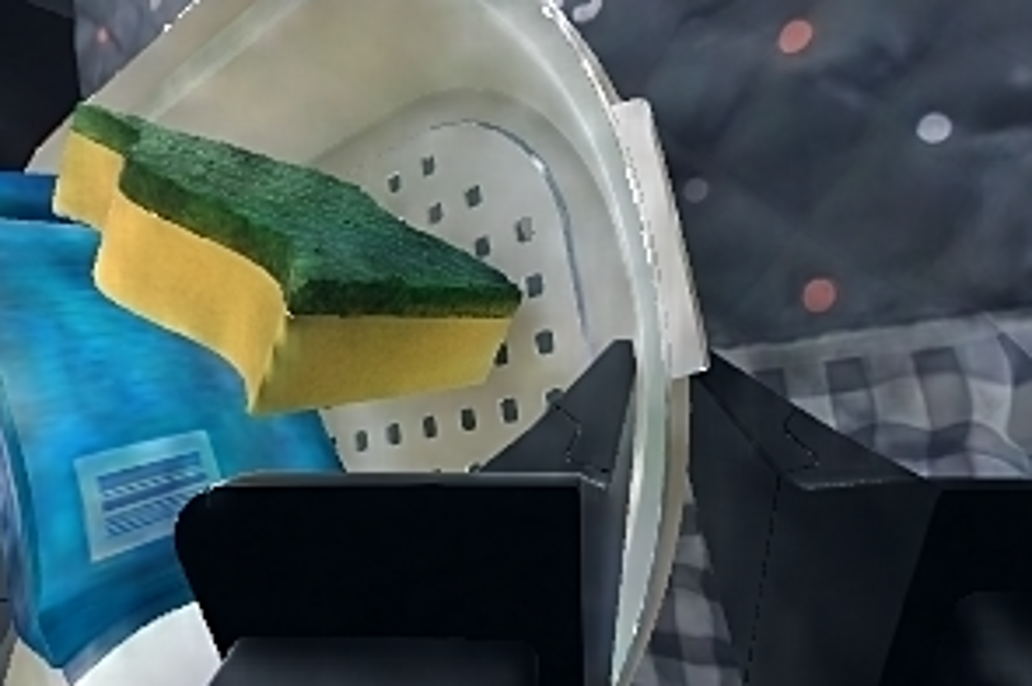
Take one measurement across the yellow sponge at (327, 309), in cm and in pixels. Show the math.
True span ≈ 12.0 cm
Opposite edges: (53, 200), (488, 374)
Span in the image = sqrt((488 - 53)^2 + (374 - 200)^2) = 469 px
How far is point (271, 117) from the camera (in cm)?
18.9
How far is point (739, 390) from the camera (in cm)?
8.1
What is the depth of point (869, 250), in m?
0.144
